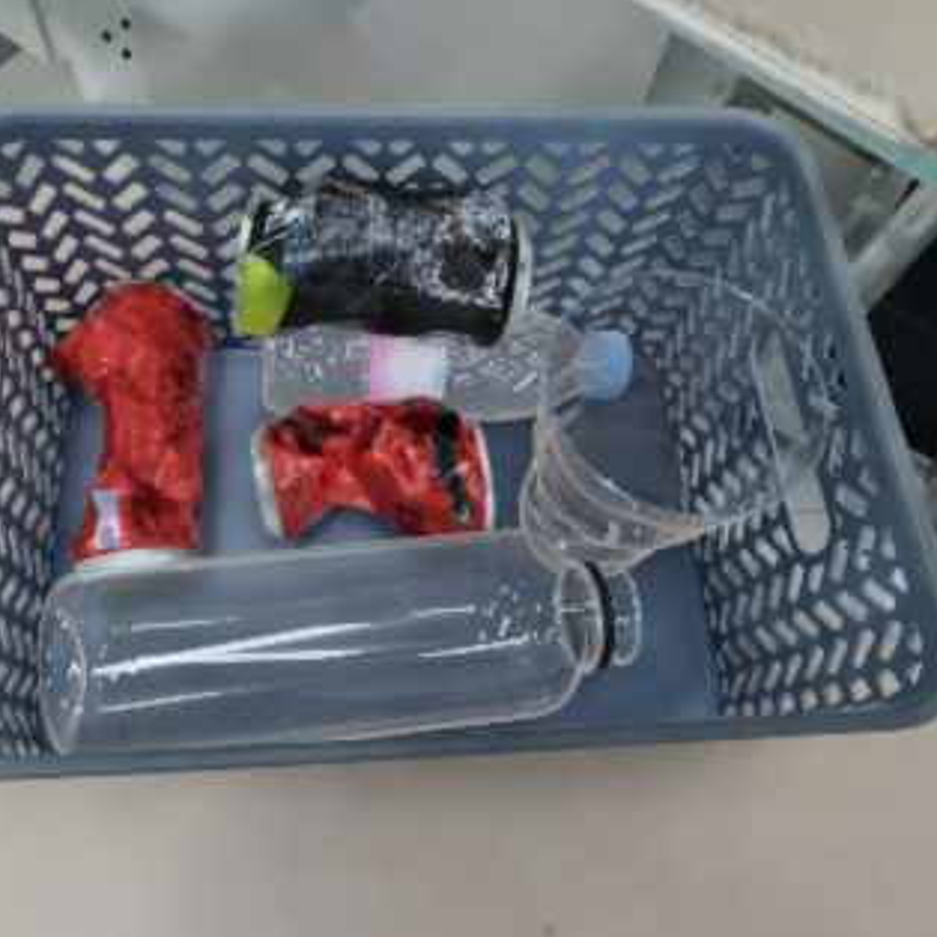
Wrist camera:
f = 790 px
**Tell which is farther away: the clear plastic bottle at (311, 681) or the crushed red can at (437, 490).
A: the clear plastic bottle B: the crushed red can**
B

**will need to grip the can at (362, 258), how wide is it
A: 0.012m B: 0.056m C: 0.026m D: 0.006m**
B

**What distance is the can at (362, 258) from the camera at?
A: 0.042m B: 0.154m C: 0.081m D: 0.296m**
D

